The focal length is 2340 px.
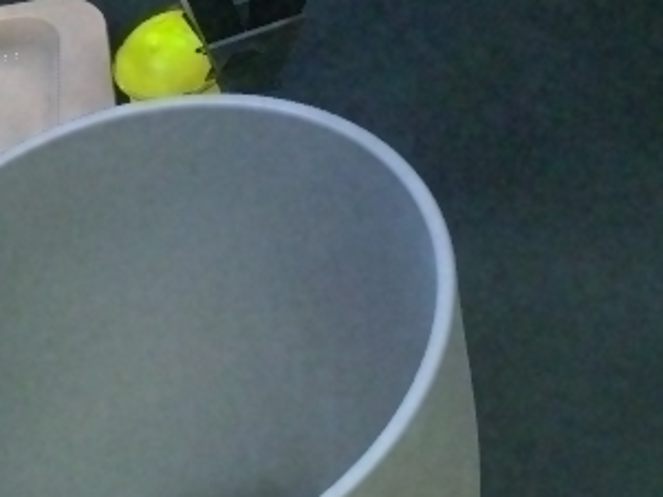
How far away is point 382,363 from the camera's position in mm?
518

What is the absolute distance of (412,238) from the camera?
467mm

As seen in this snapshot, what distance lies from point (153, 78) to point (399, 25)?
3.60 inches

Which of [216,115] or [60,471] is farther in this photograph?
[60,471]

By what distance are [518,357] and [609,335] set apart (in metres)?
0.02

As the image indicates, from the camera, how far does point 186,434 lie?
1.784 ft

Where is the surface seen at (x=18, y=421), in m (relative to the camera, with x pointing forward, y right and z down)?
(0.517, -0.069, 0.038)

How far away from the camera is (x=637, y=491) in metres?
0.53

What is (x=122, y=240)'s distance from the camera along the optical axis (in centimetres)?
51.0

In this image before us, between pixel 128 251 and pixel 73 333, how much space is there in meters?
0.02

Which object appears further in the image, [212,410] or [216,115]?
[212,410]

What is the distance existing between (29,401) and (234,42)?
3.76 inches

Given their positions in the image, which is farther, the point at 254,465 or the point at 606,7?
the point at 606,7

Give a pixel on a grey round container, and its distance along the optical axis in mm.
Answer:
[221, 273], 520 mm

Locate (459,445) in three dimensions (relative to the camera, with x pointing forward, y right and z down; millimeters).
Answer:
(449, 24, 38)

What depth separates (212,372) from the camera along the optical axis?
1.764 feet

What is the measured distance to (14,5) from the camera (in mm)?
677

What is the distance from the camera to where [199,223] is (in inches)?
20.06
